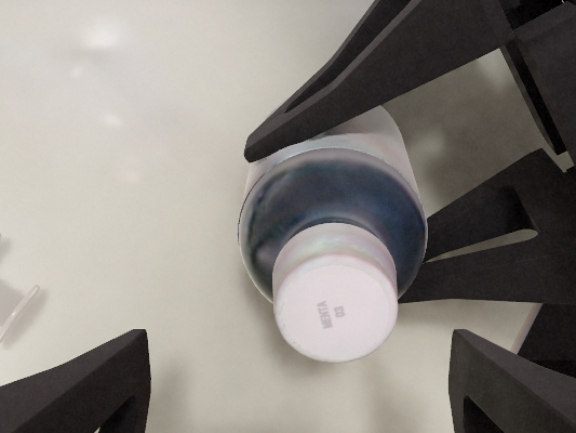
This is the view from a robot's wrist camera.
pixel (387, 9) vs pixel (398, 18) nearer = pixel (398, 18)
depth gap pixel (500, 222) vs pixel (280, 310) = 7.1 cm
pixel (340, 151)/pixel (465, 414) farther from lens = pixel (340, 151)
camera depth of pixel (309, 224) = 19.5 cm
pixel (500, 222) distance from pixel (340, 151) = 7.2 cm
